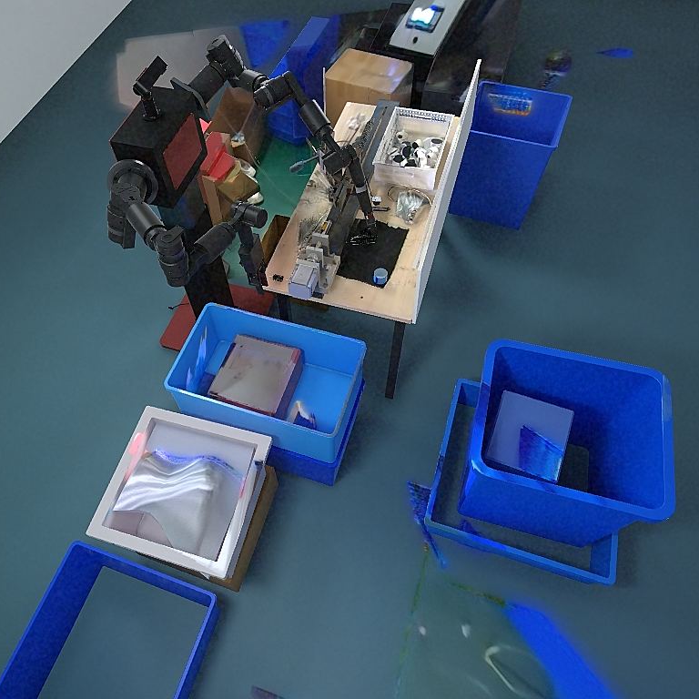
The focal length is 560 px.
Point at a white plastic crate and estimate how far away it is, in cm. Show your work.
Location: (402, 125)
Edges: (382, 138), (441, 155)
Apparent span = √((441 - 382)² + (155 - 138)²) = 61 px
Actual span ≈ 27.1 cm
Distance = focal length × actual span / apparent span = 560 × 27.1 / 61 = 248.8 cm
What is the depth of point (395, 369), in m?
2.388
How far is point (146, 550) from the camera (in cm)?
184.3
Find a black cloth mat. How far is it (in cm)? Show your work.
Location: (385, 252)
Edges: (344, 242), (397, 260)
Apparent span = √((397 - 344)² + (260 - 242)²) = 56 px
Actual span ≈ 22.5 cm
Distance = focal length × actual span / apparent span = 560 × 22.5 / 56 = 225.0 cm
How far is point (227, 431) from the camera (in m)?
2.046
